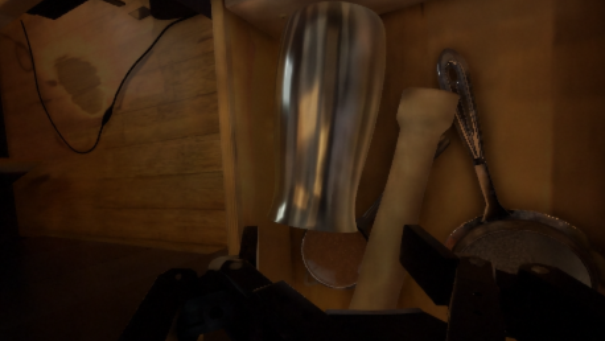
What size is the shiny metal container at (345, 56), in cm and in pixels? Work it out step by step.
True span ≈ 15.5 cm
Opposite edges: (310, 229), (338, 1)
Span in the image = √((338 − 310)² + (229 − 1)²) = 230 px
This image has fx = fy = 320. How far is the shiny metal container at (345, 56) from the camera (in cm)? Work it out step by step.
Distance from the camera = focal length × true span ÷ span in the image = 320 × 15.5 ÷ 230 = 21.6 cm
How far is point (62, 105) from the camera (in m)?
1.61
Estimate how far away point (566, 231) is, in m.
0.21
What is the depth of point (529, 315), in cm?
11.3
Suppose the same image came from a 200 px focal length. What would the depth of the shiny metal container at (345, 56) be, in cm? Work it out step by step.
Distance from the camera = focal length × true span ÷ span in the image = 200 × 15.5 ÷ 230 = 13.5 cm
